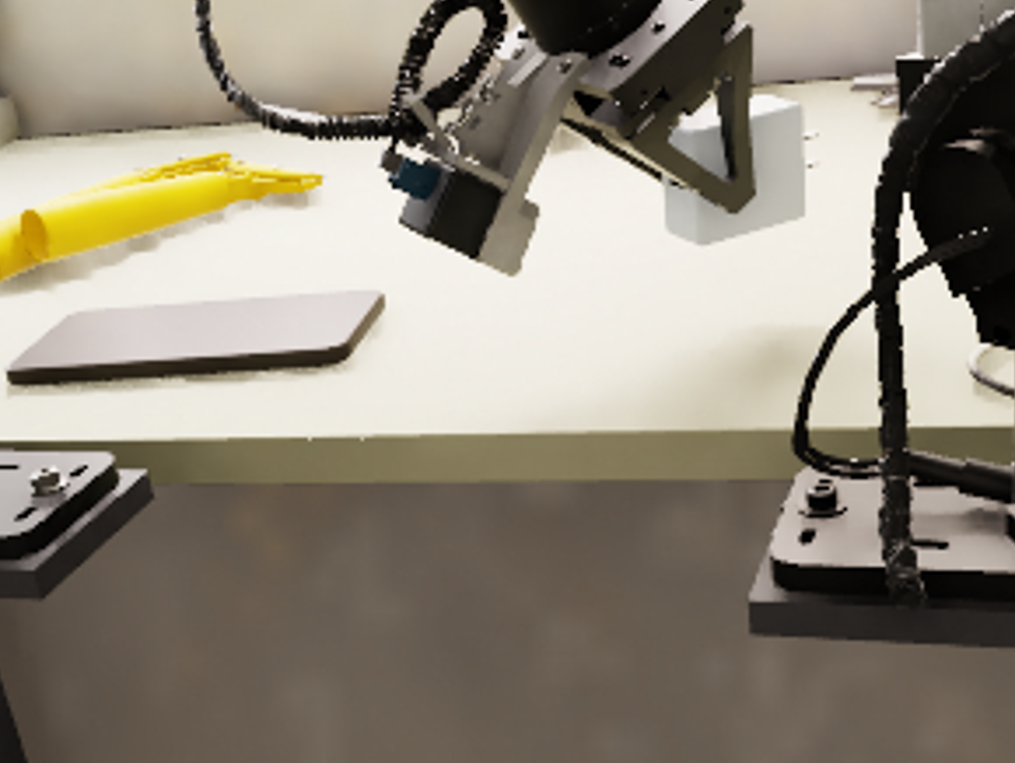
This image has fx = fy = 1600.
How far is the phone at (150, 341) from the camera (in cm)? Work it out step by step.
Physical span ≈ 17.4 cm
Opposite edges: (21, 351), (370, 326)
Apparent span = √((370 - 21)² + (351 - 326)²) = 350 px
Depth = focal length × physical span / apparent span = 1600 × 17.4 / 350 = 79.5 cm
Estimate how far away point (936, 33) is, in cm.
42.1
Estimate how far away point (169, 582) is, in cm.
150.9
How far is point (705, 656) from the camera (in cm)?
140.4
